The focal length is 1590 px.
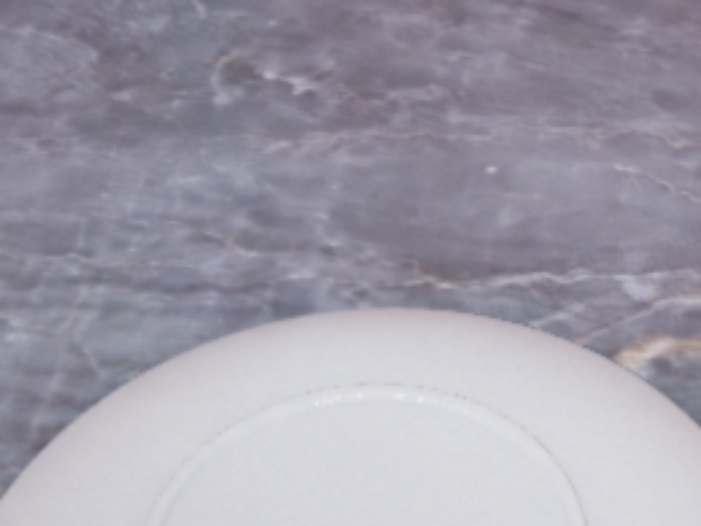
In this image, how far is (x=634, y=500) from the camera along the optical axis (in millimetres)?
342

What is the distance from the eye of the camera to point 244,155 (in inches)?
19.87

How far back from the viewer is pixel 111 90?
0.54 m

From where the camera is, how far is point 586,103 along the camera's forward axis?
513 millimetres

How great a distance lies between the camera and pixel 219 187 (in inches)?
19.43

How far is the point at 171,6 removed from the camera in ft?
1.87

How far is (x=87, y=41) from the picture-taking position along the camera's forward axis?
558 millimetres

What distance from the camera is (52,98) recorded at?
0.53 m

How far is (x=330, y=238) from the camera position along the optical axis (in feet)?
1.55
